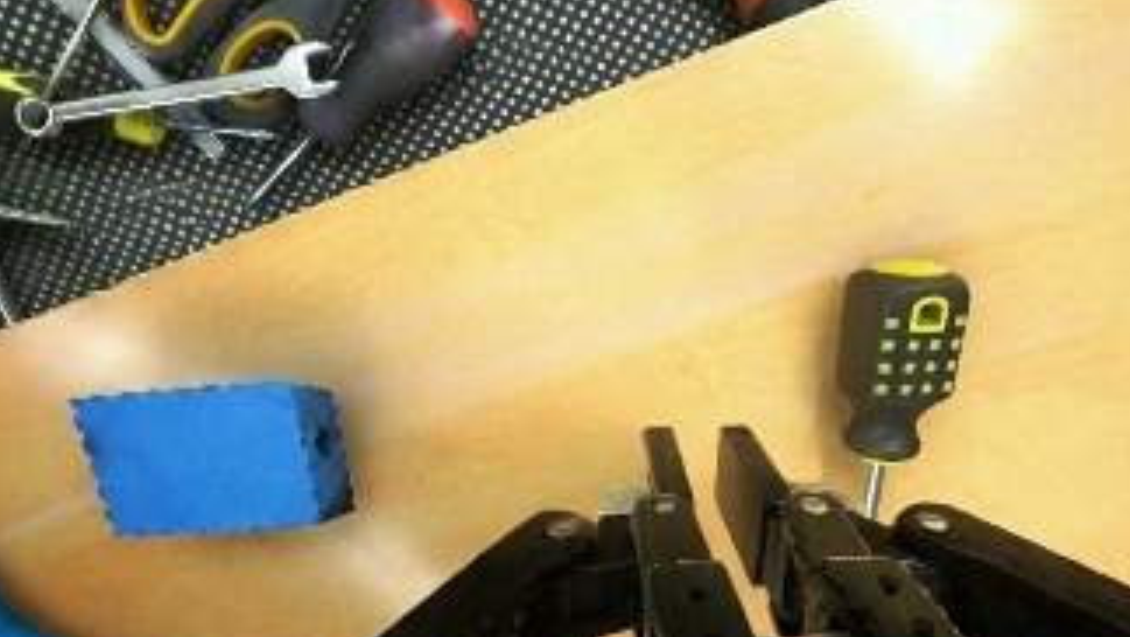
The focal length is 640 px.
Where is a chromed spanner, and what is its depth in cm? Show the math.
Position in the image: (166, 96)
Opposite edges: (21, 127), (310, 70)
Apparent size = sqrt((310 - 21)**2 + (127 - 70)**2) = 295 px
Physical size ~ 11.8 cm
Depth = focal length * physical size / apparent size = 640 * 11.8 / 295 = 25.6 cm
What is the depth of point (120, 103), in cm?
25.4
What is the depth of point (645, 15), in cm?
27.8
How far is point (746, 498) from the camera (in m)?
0.136
